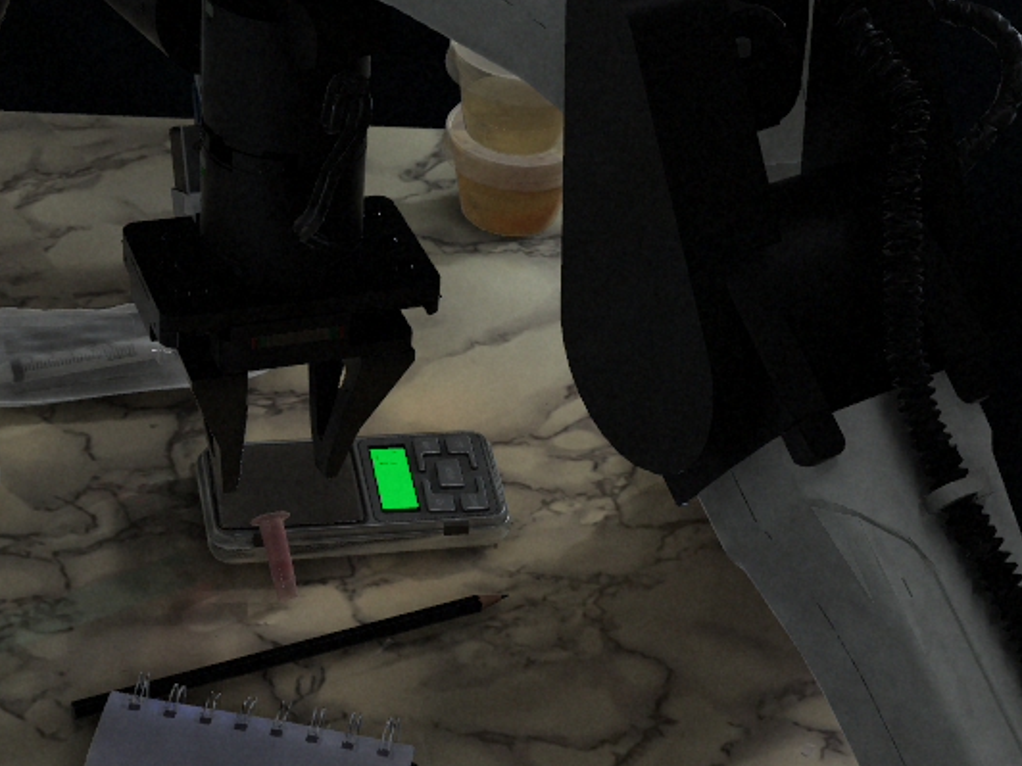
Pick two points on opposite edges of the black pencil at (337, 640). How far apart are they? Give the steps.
True size ≈ 14.6 cm
Edges: (148, 691), (507, 595)
Apparent size = √((507 - 148)² + (691 - 595)²) = 372 px
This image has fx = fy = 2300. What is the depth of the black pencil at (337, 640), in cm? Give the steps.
Distance from the camera = focal length · true size / apparent size = 2300 · 14.6 / 372 = 90.3 cm
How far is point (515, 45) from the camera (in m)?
0.616
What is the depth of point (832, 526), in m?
0.553
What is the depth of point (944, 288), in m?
0.580
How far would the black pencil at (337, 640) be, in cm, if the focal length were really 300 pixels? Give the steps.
Distance from the camera = focal length · true size / apparent size = 300 · 14.6 / 372 = 11.8 cm
